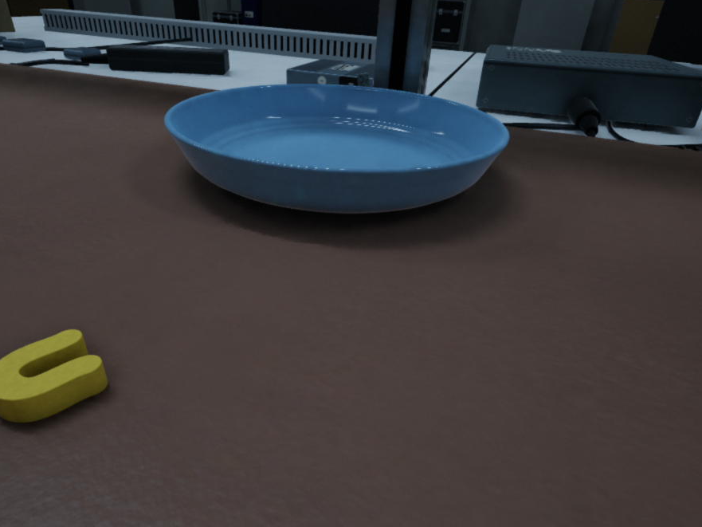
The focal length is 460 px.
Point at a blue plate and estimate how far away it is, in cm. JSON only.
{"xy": [293, 139], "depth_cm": 33.0}
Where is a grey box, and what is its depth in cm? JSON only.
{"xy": [635, 84], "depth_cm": 45.3}
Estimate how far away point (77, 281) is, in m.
0.170
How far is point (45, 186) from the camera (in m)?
0.244
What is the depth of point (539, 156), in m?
0.335
